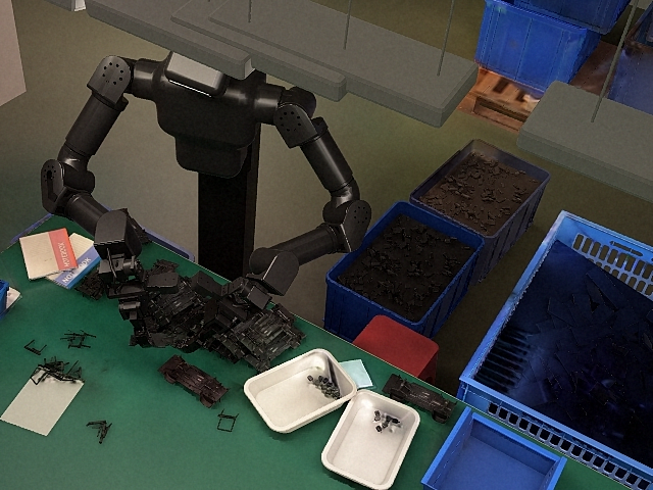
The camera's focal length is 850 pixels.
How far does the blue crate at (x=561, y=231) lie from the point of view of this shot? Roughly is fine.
2.9 meters.
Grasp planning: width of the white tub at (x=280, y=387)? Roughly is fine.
0.2 meters.
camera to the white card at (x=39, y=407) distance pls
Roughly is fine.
2.2 meters.
